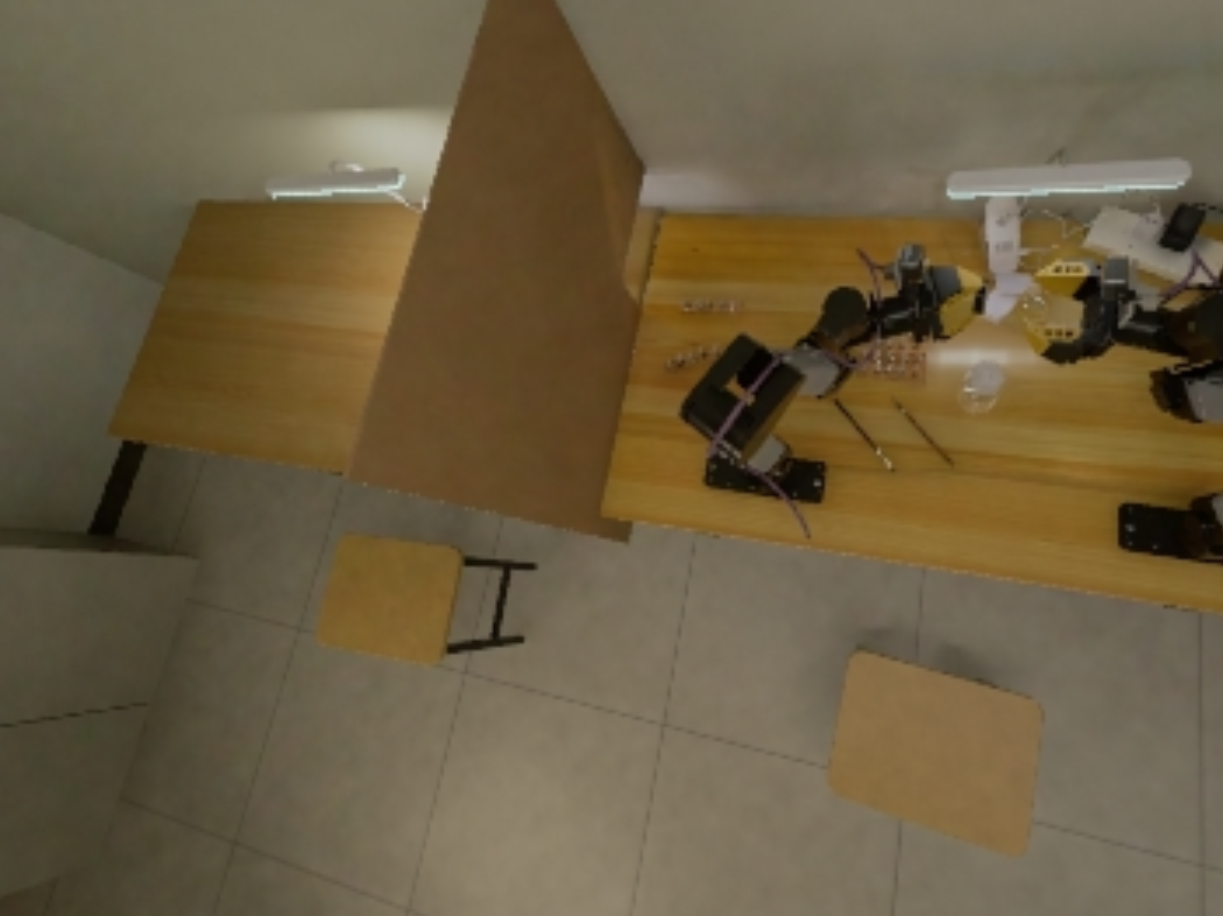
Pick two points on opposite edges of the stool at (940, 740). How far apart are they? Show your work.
Real size ≈ 25.9 cm
Edge pixels: (917, 824), (958, 678)
Size in pixels = sqrt((958 - 917)^2 + (824 - 678)^2) = 152 px
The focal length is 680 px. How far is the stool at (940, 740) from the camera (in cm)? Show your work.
Distance = focal length * real size / size in pixels = 680 * 25.9 / 152 = 115.9 cm
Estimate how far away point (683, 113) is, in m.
1.059
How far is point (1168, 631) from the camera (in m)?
1.556
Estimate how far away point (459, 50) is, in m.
1.002
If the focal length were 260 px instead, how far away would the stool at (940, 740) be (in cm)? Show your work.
Distance = focal length * real size / size in pixels = 260 * 25.9 / 152 = 44.3 cm
